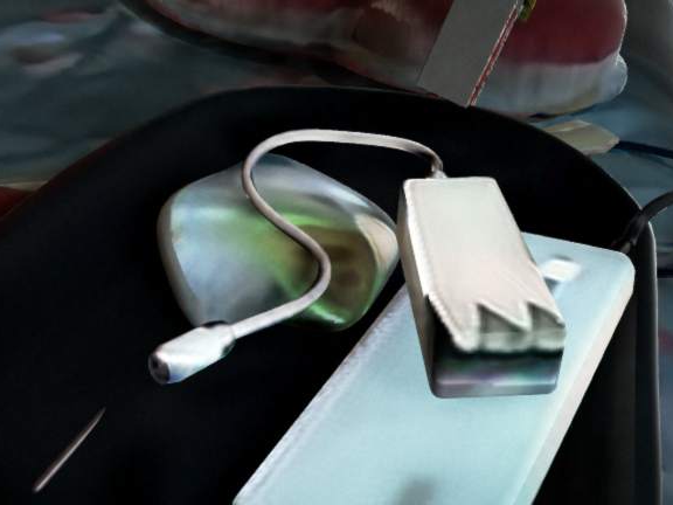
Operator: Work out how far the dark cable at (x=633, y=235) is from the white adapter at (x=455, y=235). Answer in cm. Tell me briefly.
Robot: 7.7 centimeters or so.
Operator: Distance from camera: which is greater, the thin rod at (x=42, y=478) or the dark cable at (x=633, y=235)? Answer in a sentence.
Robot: The dark cable is the more distant one.
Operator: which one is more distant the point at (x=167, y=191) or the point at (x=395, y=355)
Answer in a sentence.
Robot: That would be the point at (x=167, y=191).
